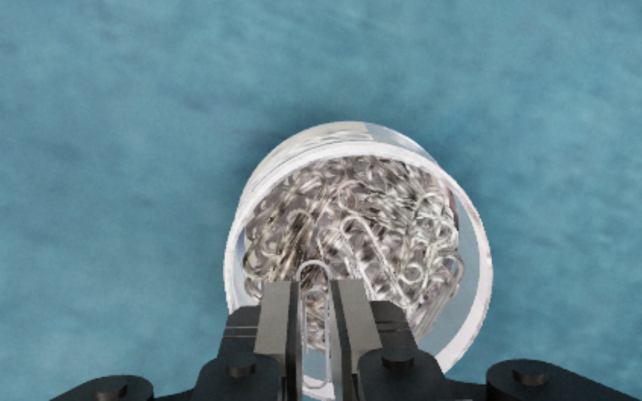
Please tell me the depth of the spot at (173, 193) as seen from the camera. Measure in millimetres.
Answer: 202 millimetres.
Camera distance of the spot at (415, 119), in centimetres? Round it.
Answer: 20 centimetres.
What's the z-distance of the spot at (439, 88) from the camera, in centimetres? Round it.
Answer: 20 centimetres.
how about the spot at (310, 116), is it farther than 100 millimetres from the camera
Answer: Yep.
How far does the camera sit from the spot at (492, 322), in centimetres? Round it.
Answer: 21 centimetres.
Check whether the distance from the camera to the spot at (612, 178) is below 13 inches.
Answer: Yep.
